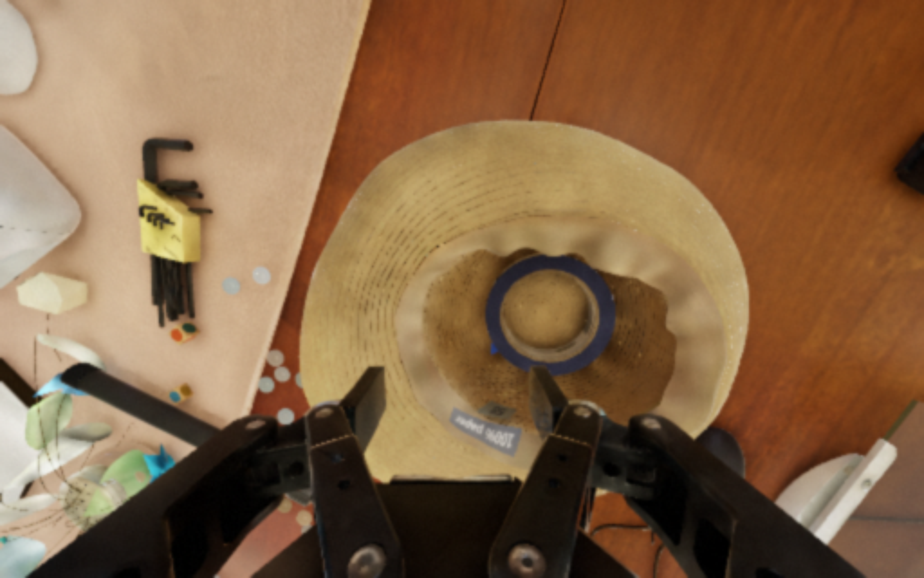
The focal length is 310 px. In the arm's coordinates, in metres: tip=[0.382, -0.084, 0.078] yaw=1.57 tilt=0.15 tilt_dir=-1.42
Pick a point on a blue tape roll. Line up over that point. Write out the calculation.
Blue tape roll: at (582, 347)
Spot straight below the gripper: (482, 303)
Gap right in the image ~ 0.088 m
Gap up in the image ~ -0.029 m
Image right, in the arm's axes = (cos(yaw), sin(yaw)) = (cos(1.57), sin(1.57)) = (0.001, 1.000)
Image up, in the arm's axes = (-sin(yaw), cos(yaw)) = (-1.000, 0.001)
Move = gap right * image right + gap up * image up = 0.088 * (0.001, 1.000) + (-0.029) * (-1.000, 0.001) = (0.029, 0.088) m
Target = tip + move = (0.382, -0.084) + (0.029, 0.088) = (0.411, 0.004) m
Distance to move = sqrt(0.029**2 + 0.088**2) = 0.093 m
Lined up already (within 0.02 m)? 0.093 >= 0.02, so no
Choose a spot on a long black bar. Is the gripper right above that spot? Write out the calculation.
Long black bar: at (161, 410)
Spot straight below the gripper: (482, 303)
Gap right in the image ~ -0.355 m
Gap up in the image ~ -0.126 m
Image right, in the arm's axes = (cos(yaw), sin(yaw)) = (cos(1.57), sin(1.57)) = (0.001, 1.000)
Image up, in the arm's axes = (-sin(yaw), cos(yaw)) = (-1.000, 0.001)
Move = gap right * image right + gap up * image up = -0.355 * (0.001, 1.000) + (-0.126) * (-1.000, 0.001) = (0.126, -0.355) m
Target = tip + move = (0.382, -0.084) + (0.126, -0.355) = (0.508, -0.439) m
Distance to move = sqrt(0.126**2 + (-0.355)**2) = 0.377 m
Lined up (within 0.02 m)? 0.377 >= 0.02, so no
